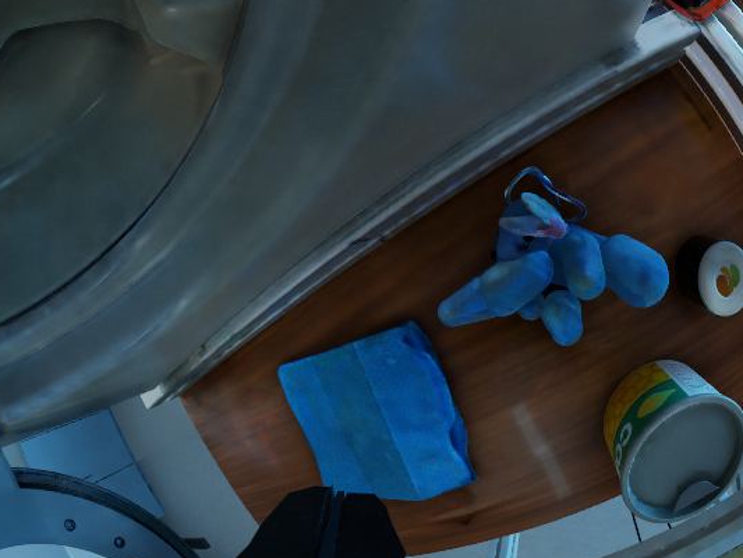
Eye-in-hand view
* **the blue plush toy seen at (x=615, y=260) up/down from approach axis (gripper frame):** 0.08 m up
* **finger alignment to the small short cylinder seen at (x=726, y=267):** 0.17 m to the right, 0.08 m up
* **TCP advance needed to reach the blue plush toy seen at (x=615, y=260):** 0.03 m
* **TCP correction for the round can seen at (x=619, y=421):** 0.12 m to the right, 0.00 m up
